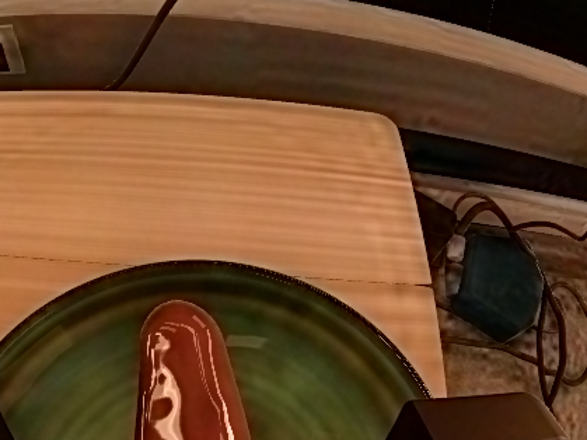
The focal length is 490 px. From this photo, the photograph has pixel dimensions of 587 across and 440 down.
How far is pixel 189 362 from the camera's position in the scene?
5.52 inches

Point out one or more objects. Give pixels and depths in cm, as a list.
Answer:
- red pepper (178, 405): 13.2 cm
- dark blue box (507, 271): 79.0 cm

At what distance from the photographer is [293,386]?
20.4 cm

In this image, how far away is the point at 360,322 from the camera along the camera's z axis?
0.191 m

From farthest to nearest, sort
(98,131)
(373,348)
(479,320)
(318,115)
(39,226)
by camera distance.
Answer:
(479,320) > (318,115) > (98,131) > (39,226) > (373,348)

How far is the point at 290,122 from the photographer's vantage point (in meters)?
0.330

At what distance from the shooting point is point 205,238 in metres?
0.263

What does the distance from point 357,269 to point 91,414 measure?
159 millimetres

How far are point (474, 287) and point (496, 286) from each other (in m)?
0.047

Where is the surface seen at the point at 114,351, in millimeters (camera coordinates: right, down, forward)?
(-75, 55, 190)

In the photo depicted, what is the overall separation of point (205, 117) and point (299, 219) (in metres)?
0.099

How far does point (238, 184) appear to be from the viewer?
29.0 centimetres

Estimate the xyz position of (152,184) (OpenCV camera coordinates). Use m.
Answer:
(-0.083, -0.022, 0.279)

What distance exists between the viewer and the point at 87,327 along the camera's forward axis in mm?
182

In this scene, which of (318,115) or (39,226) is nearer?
(39,226)

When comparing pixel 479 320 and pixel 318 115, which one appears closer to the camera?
pixel 318 115

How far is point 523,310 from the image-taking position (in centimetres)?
75.2

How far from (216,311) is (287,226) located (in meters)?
0.089
